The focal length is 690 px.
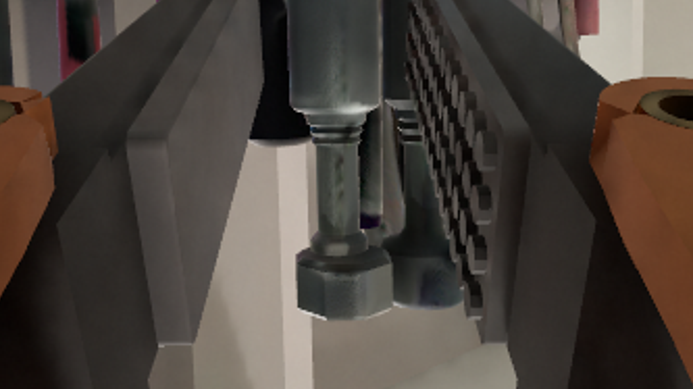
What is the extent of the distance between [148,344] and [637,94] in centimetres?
4.1

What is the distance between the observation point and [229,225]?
32.1cm

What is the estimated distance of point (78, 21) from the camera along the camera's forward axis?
0.139 meters

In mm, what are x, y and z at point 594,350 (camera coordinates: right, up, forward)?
(14, -9, 42)

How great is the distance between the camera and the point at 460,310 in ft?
1.679

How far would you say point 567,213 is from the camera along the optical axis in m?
0.042

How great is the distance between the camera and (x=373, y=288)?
11.7 centimetres

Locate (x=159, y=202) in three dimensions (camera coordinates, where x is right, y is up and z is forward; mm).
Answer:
(-14, 0, 52)

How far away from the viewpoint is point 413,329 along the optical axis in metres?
0.480

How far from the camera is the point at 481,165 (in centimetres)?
5.2

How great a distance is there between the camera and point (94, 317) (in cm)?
4.4

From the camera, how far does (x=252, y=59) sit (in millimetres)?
99

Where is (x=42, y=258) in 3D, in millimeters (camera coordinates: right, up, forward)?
(-17, -3, 38)
